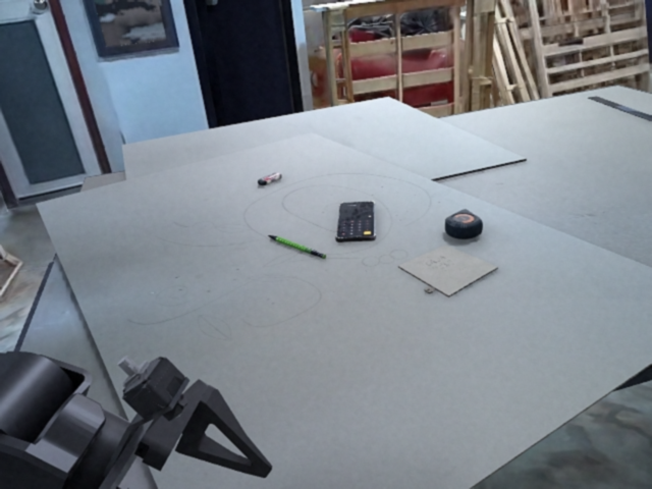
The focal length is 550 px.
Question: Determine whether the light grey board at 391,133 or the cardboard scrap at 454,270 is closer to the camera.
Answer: cardboard scrap

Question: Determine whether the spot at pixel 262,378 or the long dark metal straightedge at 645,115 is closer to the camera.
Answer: spot at pixel 262,378

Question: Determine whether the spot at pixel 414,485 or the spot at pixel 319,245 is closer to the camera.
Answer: spot at pixel 414,485

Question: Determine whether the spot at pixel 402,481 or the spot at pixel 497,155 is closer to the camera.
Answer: spot at pixel 402,481

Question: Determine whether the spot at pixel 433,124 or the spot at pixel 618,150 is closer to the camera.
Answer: spot at pixel 618,150

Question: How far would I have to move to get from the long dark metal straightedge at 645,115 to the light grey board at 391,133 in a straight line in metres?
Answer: 0.73

